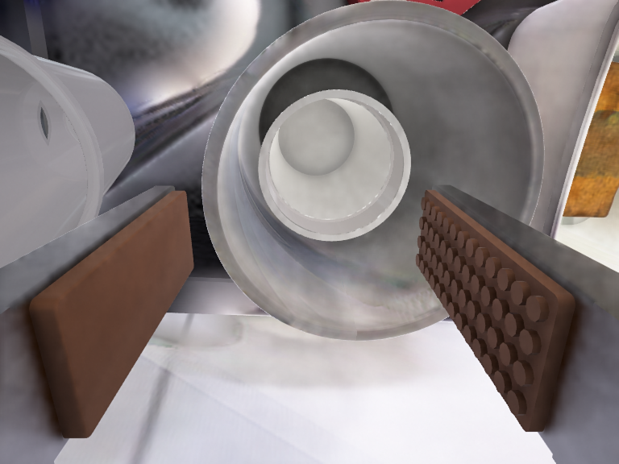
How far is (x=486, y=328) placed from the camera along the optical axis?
6.2cm

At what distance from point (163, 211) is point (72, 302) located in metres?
0.03

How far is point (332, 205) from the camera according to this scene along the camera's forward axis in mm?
231

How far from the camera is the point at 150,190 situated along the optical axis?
0.09m

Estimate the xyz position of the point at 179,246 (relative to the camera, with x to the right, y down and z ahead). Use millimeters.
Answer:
(-29, 3, 89)

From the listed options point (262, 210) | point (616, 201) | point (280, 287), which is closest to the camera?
point (280, 287)

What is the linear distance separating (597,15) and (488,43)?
0.10 meters

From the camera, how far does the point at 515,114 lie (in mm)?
136

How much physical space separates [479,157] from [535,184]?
3.3cm

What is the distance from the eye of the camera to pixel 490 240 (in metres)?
0.06

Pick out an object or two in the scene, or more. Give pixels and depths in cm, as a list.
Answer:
- white plastic cup (337, 167): 28.1 cm

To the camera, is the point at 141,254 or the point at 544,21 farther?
the point at 544,21

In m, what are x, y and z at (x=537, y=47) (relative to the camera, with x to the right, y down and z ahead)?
(0.129, -0.105, 0.227)

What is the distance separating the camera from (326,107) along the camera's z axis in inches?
10.44

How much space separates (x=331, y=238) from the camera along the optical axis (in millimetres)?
198

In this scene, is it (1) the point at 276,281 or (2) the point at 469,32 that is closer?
(2) the point at 469,32

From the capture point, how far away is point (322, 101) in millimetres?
264

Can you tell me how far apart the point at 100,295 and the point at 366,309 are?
0.13 m
